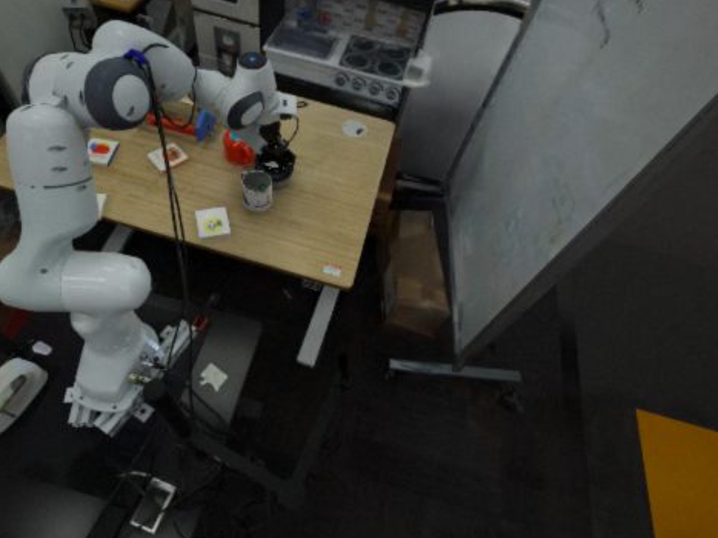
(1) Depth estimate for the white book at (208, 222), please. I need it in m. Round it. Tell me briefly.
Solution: About 1.2 m from the camera.
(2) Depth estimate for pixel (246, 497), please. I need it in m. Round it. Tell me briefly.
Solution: About 1.6 m from the camera.
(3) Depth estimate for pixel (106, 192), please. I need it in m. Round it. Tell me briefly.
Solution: About 1.2 m from the camera.
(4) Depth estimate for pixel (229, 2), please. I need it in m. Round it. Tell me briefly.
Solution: About 1.5 m from the camera.
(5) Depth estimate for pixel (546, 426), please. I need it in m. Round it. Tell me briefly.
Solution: About 2.0 m from the camera.
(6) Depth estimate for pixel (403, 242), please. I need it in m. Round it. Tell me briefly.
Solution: About 2.0 m from the camera.
